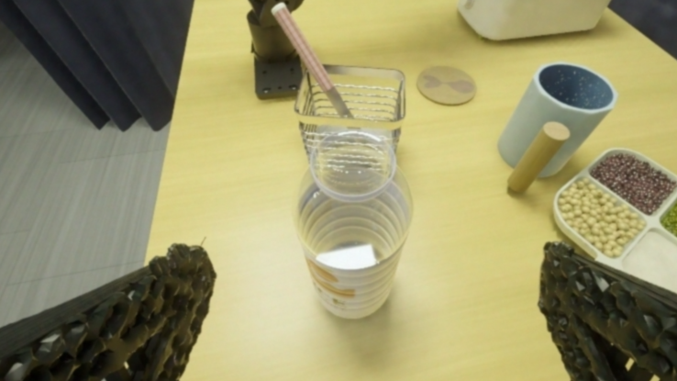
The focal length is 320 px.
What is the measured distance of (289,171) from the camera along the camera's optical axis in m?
0.390

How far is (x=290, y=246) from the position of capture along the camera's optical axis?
1.106 ft

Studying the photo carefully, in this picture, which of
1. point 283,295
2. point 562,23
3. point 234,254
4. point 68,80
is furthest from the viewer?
point 68,80

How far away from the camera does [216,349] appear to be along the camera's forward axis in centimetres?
28.9

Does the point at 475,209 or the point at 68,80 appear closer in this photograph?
the point at 475,209

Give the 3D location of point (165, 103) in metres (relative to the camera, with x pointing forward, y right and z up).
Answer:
(1.446, -0.748, 0.387)

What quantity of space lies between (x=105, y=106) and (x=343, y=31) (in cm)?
123.8

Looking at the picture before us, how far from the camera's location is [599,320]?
0.063 m

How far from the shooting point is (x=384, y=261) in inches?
7.32

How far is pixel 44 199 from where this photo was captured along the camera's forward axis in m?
1.291

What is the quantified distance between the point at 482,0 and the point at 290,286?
1.728 feet

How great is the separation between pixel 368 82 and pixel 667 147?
1.364 ft

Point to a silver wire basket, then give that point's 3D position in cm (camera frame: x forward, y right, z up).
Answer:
(333, 70), at (34.1, -0.3, 13.1)

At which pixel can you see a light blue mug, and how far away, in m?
(536, 120), 0.318 m

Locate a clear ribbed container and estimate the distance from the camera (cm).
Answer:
[361, 213], 16.1 cm

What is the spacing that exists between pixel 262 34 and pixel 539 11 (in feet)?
1.444

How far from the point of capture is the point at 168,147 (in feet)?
1.374

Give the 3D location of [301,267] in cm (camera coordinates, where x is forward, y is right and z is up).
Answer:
(32.4, -3.4, -7.6)

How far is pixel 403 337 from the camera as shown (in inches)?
11.21

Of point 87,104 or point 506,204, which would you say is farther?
point 87,104

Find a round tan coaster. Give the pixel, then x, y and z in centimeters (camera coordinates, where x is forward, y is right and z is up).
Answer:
(448, 87), at (45.9, 16.7, 15.5)
